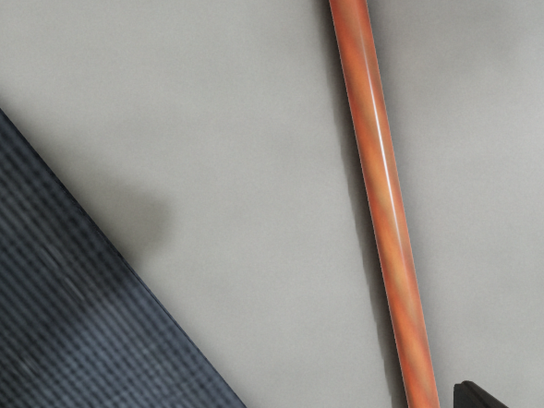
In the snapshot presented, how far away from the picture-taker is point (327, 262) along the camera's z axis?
16.9 cm

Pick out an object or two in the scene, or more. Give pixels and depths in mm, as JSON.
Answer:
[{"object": "red straw", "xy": [373, 165], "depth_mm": 153}]

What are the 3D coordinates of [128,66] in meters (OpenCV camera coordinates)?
(-0.035, -0.034, 0.150)

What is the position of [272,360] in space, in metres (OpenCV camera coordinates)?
(0.000, 0.043, 0.177)

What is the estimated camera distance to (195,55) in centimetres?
15.0

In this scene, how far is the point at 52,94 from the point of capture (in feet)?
0.494

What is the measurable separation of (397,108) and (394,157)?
13 mm

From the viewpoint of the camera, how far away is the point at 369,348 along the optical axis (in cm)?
17.7

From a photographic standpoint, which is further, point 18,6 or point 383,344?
point 383,344

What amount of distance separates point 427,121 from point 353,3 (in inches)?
1.45

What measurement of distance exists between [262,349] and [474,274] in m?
0.060

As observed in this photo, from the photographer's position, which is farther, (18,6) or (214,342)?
(214,342)

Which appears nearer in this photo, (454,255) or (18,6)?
(18,6)

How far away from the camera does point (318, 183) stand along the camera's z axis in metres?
0.162

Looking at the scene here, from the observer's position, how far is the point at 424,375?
17.1cm

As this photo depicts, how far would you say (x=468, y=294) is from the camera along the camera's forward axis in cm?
17.4

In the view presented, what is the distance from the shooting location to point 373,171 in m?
0.153

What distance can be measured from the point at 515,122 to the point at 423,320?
5.6 centimetres
